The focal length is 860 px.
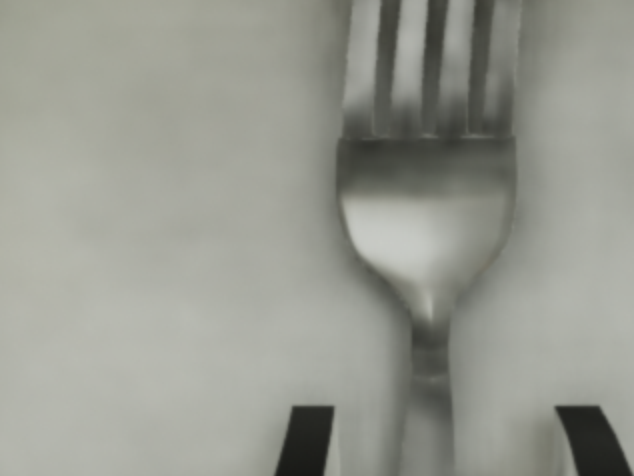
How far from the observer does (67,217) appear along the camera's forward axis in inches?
5.48

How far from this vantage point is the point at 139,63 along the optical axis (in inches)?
5.17

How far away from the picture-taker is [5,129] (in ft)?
0.442

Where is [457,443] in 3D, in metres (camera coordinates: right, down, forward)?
(0.025, 0.035, 0.152)

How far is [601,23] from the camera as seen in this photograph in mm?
129

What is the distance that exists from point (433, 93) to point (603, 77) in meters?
0.028

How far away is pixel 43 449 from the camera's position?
15.2 cm

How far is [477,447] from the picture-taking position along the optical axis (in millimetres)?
152

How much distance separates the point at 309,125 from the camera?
134 millimetres

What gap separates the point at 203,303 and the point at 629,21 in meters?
0.082

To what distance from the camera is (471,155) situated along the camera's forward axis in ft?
0.432

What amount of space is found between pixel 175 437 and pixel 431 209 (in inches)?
2.30

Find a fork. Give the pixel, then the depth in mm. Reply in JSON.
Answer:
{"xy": [417, 233], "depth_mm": 133}

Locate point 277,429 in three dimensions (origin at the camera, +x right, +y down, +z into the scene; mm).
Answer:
(-6, 32, 151)
